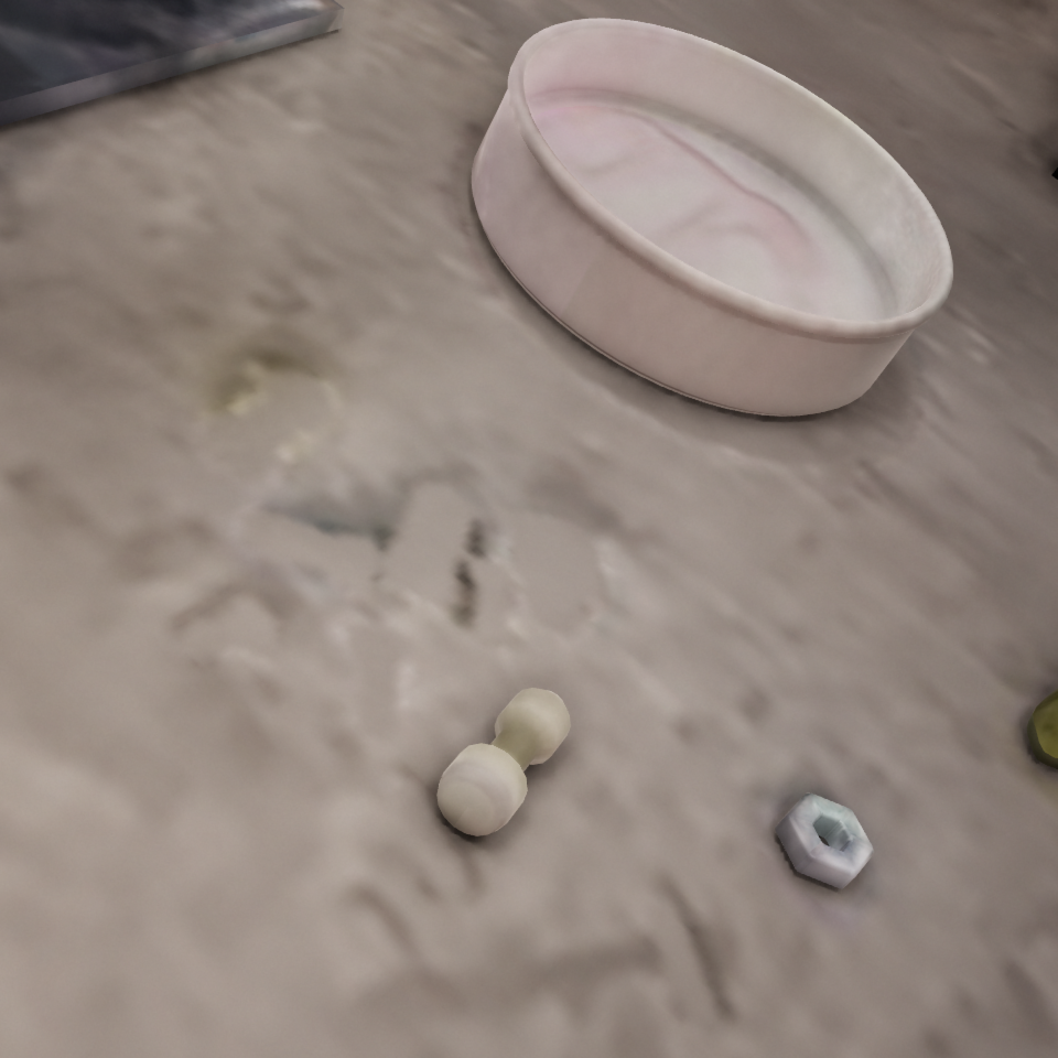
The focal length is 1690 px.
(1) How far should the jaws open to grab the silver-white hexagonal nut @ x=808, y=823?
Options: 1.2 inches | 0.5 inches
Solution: 0.5 inches
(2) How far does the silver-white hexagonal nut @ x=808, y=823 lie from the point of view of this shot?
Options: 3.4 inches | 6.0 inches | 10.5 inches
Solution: 10.5 inches
